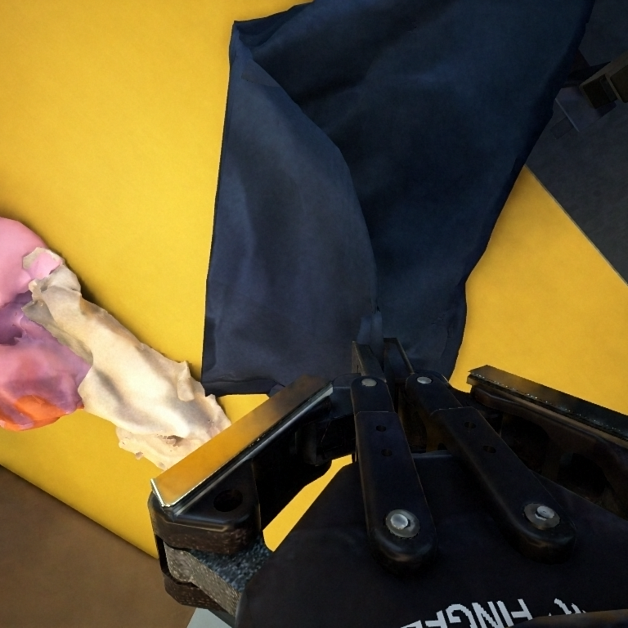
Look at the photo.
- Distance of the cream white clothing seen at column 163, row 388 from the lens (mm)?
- 376 mm.
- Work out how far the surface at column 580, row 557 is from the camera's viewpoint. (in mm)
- 68 mm.
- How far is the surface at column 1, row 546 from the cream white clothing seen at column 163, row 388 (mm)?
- 447 mm.
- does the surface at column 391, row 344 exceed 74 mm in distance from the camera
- Yes.
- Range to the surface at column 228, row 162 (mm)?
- 174 mm.
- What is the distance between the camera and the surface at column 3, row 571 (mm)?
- 542 mm.
